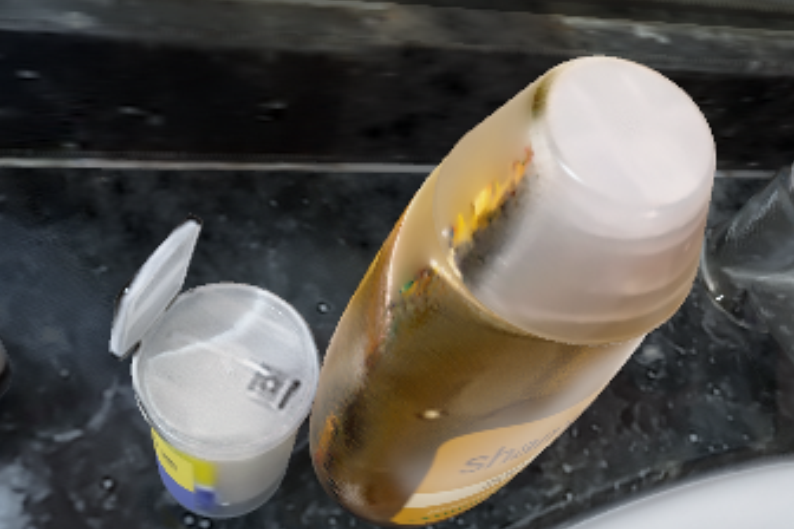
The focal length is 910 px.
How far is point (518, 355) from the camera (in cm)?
14.1
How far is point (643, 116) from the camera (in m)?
0.127
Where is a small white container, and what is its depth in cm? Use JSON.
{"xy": [225, 343], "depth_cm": 18.4}
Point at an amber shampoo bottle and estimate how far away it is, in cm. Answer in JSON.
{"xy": [405, 407], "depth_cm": 15.7}
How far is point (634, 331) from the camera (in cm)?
13.7
